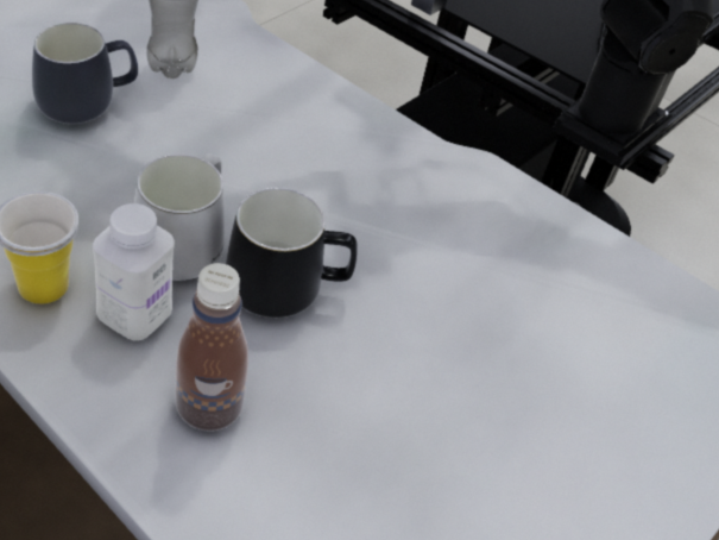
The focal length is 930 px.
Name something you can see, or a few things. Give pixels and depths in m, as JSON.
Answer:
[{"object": "yellow cup", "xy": [31, 221], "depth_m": 0.830}, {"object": "black cup", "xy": [294, 268], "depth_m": 0.833}, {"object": "brown coffee bottle", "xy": [221, 341], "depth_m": 0.708}, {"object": "dark blue mug", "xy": [61, 50], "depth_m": 1.032}, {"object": "white bottle", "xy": [140, 294], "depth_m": 0.785}]

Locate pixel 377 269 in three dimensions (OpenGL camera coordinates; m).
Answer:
(0.016, 0.001, -0.944)

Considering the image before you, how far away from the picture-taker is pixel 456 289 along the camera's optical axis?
3.094 feet

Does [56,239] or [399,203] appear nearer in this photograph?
[56,239]

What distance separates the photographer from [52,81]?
3.182ft

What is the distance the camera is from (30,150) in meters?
0.981

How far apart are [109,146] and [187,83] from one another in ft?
0.494

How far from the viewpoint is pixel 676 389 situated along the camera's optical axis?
2.963 feet

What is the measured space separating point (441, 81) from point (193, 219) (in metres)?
0.995

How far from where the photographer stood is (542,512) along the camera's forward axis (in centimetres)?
79.1

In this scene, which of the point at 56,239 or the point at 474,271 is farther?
the point at 474,271

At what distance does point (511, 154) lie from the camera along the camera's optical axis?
5.233ft

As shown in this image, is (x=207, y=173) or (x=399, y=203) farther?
(x=399, y=203)

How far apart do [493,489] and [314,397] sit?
0.163m

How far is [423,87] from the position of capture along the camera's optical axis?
177.2 centimetres

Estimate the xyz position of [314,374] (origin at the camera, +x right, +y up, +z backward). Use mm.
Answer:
(-42, -93, -843)

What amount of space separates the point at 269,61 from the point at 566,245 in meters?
0.429

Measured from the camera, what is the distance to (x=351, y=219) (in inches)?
38.88
